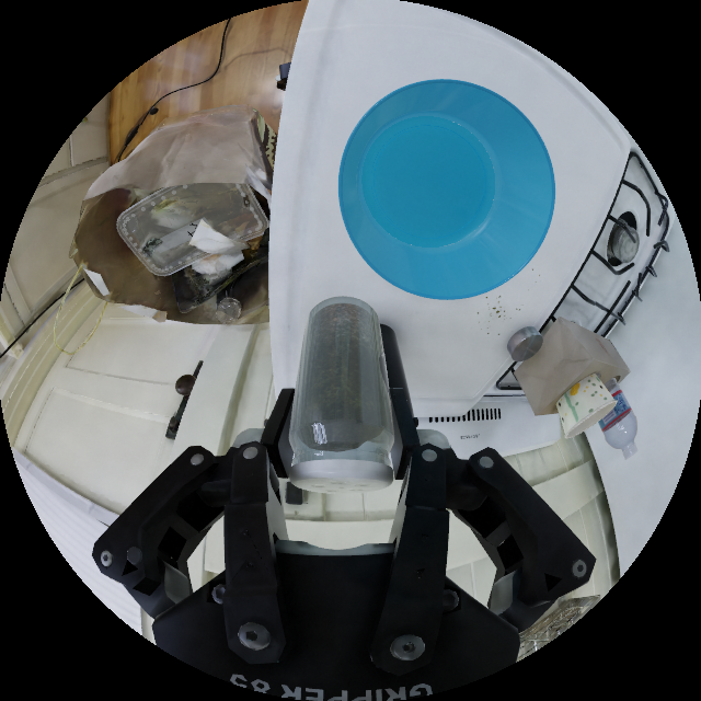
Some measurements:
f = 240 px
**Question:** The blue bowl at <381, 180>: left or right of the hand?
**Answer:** Right

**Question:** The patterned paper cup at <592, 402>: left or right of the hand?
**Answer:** Right

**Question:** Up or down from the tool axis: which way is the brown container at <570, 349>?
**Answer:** Down

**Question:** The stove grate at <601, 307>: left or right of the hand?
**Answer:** Right

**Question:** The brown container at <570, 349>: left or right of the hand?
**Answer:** Right

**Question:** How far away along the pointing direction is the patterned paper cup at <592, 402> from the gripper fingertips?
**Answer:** 1.6 in

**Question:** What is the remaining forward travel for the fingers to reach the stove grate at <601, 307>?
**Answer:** 5.2 in

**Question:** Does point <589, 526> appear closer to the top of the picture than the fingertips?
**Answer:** No

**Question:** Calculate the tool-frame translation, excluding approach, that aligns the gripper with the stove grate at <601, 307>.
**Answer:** 14.8 in right, then 1.5 in up

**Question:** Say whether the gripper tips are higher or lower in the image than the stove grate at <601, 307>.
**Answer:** Lower

